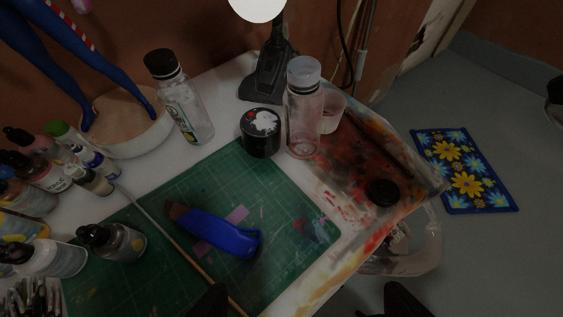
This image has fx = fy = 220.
Input: Please tell me the depth of the clear tall bottle seen at <176, 101> as seen from the camera.
a. 280 millimetres b. 163 millimetres c. 95 millimetres d. 481 millimetres
Output: a
Input: How far is the blue flowered mat seen at <458, 154> from me, looking through this camera?
a. 1170 millimetres b. 815 millimetres
Output: a
Input: Compute the depth of the black jar lid seen at <380, 195> in camera coordinates.
a. 2702 millimetres b. 299 millimetres c. 623 millimetres d. 1297 millimetres
Output: b
Input: Distance of the blue flowered mat seen at <458, 154> relative to the clear tall bottle seen at <176, 101>?
a. 3920 millimetres b. 1398 millimetres c. 2341 millimetres
Output: b
